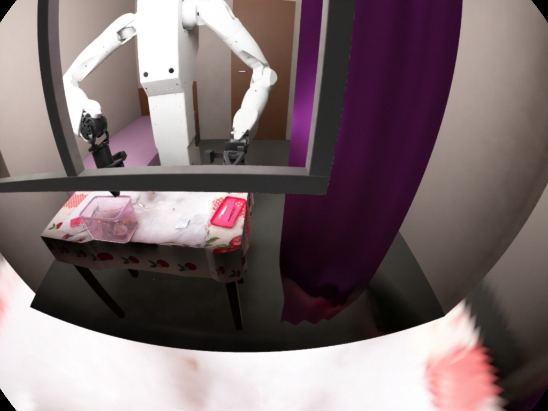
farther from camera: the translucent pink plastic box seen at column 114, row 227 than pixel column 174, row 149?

No.

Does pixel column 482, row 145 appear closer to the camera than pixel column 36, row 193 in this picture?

Yes.

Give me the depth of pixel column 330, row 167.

13.4 inches.

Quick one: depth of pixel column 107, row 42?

23.8 inches.

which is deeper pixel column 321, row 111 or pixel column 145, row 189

Pixel column 145, row 189.

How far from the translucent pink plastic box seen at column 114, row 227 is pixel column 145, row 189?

12.6 inches.

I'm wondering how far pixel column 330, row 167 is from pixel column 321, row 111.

3.6 inches.

